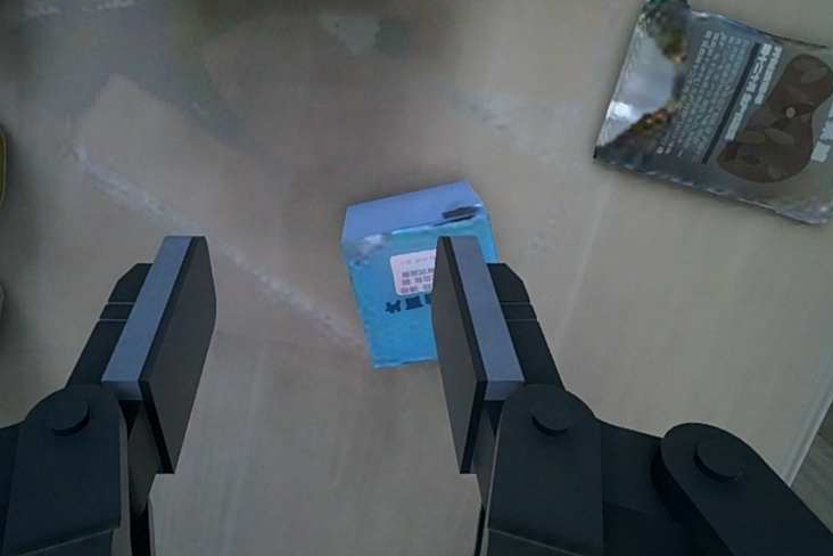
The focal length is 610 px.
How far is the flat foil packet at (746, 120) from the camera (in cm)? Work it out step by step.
Actual size ~ 8.7 cm
Edge pixels: (724, 195), (773, 35)
Size in the image = sqrt((773 - 724)**2 + (195 - 35)**2) = 167 px
Distance = focal length * actual size / size in the image = 610 * 8.7 / 167 = 31.8 cm
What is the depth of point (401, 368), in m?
0.397
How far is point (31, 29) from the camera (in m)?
0.347
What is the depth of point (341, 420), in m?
0.410
